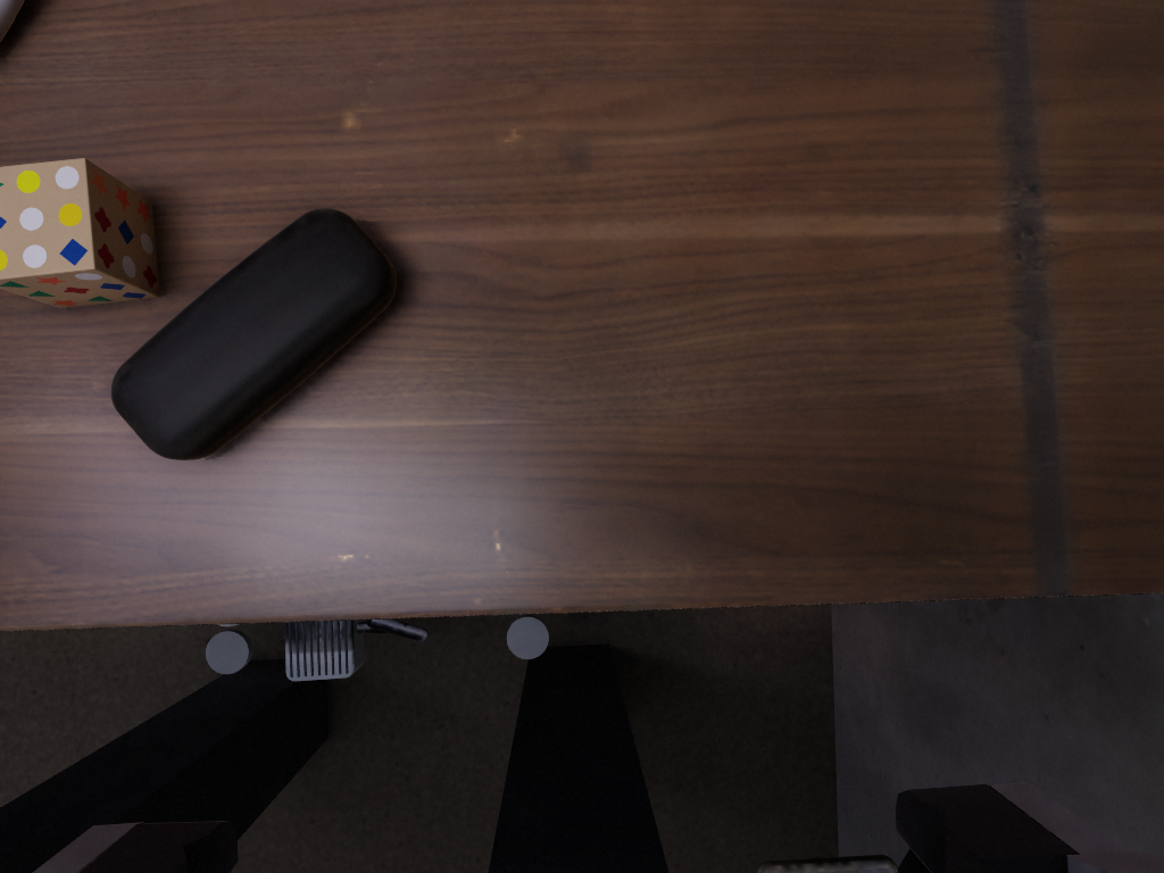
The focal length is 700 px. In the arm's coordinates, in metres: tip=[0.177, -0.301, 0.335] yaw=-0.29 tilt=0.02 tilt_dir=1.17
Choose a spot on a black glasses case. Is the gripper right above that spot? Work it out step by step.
Black glasses case: at (329, 280)
Where the gripper would land: (565, 553)
Offset right in the picture: about -0.118 m
Offset up in the picture: about 0.150 m
Picture right, in the arm's axes = (cos(yaw), sin(yaw)) = (cos(-0.29), sin(-0.29)) = (0.958, -0.286)
Picture up, in the arm's axes = (-sin(yaw), cos(yaw)) = (0.286, 0.958)
Move = offset right * picture right + offset up * picture up = -0.118 * (0.958, -0.286) + 0.150 * (0.286, 0.958) = (-0.070, 0.177) m
Target = tip + move = (0.177, -0.301) + (-0.070, 0.177) = (0.107, -0.124) m
Distance to move = sqrt((-0.070)^2 + 0.177^2) = 0.190 m
Lined up (within 0.02 m)? 0.190 >= 0.02, so no
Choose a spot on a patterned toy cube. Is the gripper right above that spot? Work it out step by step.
Patterned toy cube: at (51, 222)
Where the gripper would land: (565, 553)
Offset right in the picture: about -0.246 m
Offset up in the picture: about 0.177 m
Picture right, in the arm's axes = (cos(yaw), sin(yaw)) = (cos(-0.29), sin(-0.29)) = (0.958, -0.286)
Picture up, in the arm's axes = (-sin(yaw), cos(yaw)) = (0.286, 0.958)
Move = offset right * picture right + offset up * picture up = -0.246 * (0.958, -0.286) + 0.177 * (0.286, 0.958) = (-0.185, 0.240) m
Target = tip + move = (0.177, -0.301) + (-0.185, 0.240) = (-0.008, -0.061) m
Distance to move = sqrt((-0.185)^2 + 0.240^2) = 0.303 m
Lined up (within 0.02 m)? 0.303 >= 0.02, so no
